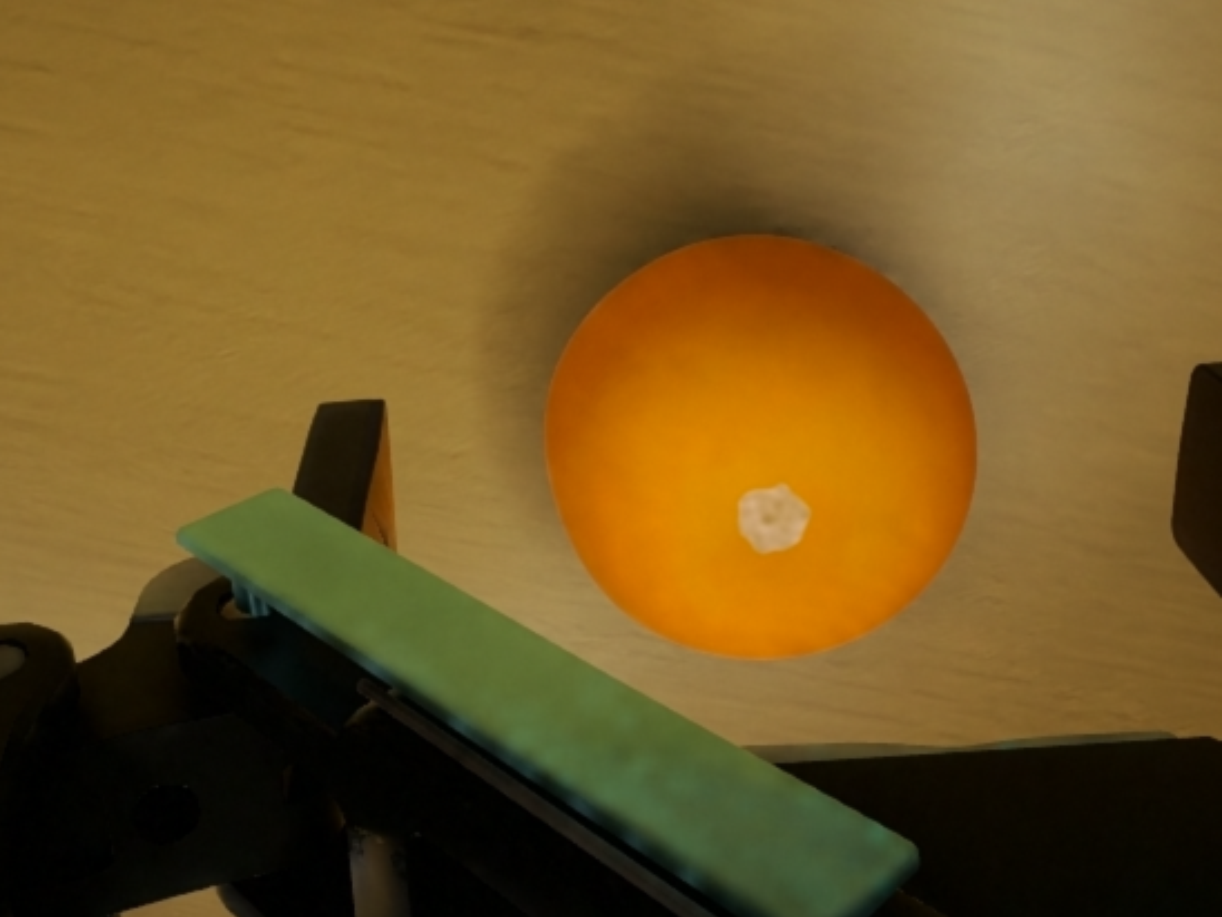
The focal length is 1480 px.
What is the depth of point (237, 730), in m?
0.110
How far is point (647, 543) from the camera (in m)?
0.243
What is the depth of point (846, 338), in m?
0.237
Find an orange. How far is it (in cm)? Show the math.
Location: (743, 400)
Edge pixels: (665, 254), (856, 637)
Span in the image = √((856 − 665)² + (637 − 254)²) = 428 px
True span ≈ 7.2 cm
Distance from the camera = focal length × true span ÷ span in the image = 1480 × 7.2 ÷ 428 = 24.9 cm
